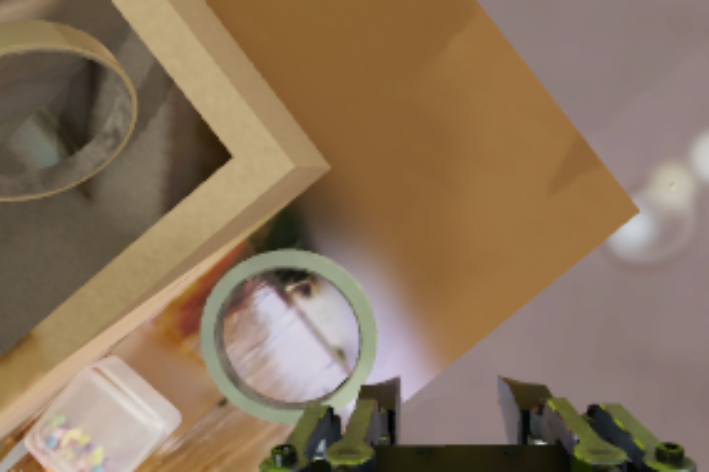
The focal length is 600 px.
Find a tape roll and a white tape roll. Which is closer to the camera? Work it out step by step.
Tape roll: at (38, 185), depth ≈ 29.1 cm
White tape roll: at (232, 383), depth ≈ 32.9 cm
Compare the depths: 29.1 < 32.9
Closer to the camera: tape roll
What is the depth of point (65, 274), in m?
0.317
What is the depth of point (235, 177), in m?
0.223
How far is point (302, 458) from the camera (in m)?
0.123
